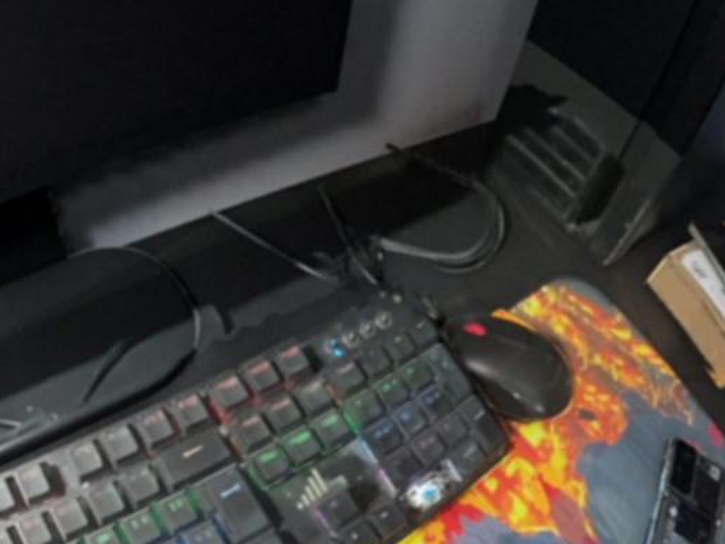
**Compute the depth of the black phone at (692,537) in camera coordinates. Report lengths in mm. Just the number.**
294

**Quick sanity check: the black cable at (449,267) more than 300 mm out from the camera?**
yes

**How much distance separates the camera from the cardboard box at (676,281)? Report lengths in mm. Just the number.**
428

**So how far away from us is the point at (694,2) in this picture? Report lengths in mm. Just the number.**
306

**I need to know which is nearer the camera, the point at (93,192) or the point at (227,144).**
point at (93,192)

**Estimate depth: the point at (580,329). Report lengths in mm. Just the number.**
403

